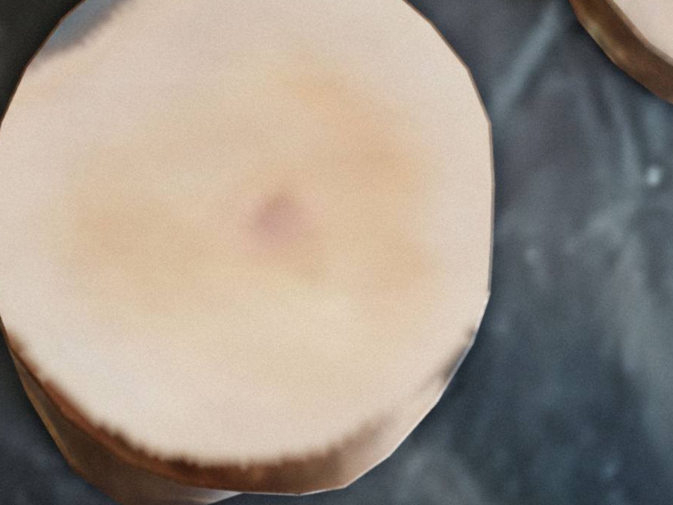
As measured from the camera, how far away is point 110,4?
140 mm

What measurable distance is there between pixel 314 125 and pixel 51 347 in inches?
2.10

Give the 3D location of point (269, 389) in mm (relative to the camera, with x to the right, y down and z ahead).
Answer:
(-10, 21, 141)

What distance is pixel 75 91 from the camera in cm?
14.0

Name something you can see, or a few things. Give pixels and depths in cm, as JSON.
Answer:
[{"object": "large wooden disc", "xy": [229, 275], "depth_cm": 14.1}]

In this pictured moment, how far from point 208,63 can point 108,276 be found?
0.04m

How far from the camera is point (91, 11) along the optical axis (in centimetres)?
14.0

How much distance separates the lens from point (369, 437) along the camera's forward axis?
0.464 feet

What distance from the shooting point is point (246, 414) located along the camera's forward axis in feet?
0.46

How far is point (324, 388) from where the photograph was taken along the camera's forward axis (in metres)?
0.14

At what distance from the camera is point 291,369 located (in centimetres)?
14.1

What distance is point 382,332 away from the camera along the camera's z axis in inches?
5.56

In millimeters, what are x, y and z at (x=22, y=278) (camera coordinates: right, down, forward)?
(-49, 4, 140)

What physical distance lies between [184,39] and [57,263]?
4.0cm

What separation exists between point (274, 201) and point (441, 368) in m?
0.04
